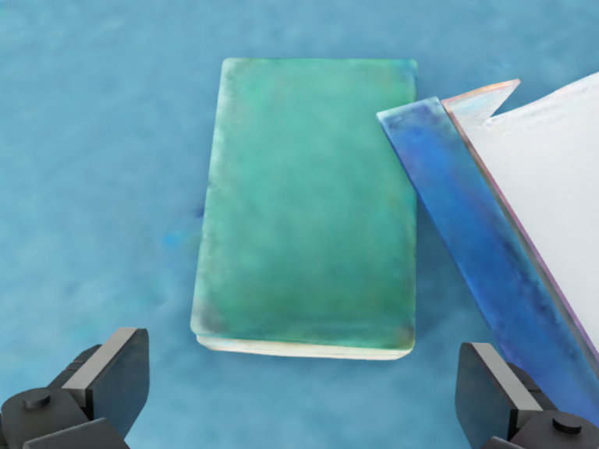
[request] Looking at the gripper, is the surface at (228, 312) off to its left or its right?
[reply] left
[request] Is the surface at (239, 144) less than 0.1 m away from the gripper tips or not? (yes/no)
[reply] yes
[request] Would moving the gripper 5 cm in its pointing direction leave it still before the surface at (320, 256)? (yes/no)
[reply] no
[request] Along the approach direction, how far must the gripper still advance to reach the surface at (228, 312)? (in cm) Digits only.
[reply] 1.8
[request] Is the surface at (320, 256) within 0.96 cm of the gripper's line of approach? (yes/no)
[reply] no
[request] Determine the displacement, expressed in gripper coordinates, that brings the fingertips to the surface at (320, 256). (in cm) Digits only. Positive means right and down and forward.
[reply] [0.5, -2.3, 2.8]
